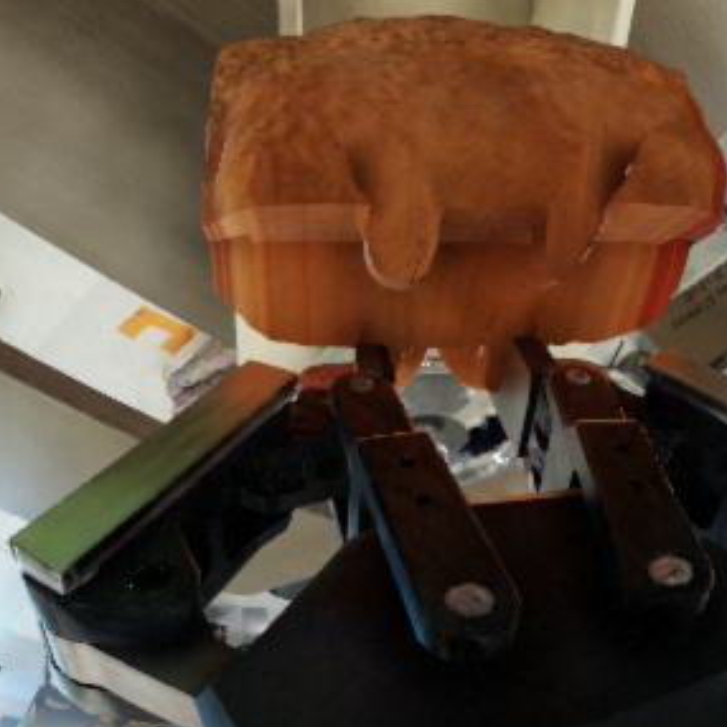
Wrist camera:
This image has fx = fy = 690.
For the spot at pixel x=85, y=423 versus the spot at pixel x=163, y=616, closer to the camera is the spot at pixel x=163, y=616.
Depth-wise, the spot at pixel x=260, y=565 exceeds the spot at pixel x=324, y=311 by 11 inches.
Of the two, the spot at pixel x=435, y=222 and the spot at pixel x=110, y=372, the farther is the spot at pixel x=110, y=372.
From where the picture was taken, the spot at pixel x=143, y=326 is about 60 inches away.
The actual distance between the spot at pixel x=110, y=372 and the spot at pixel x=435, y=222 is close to 66 inches.
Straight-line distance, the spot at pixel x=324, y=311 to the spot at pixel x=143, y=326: 58 inches.
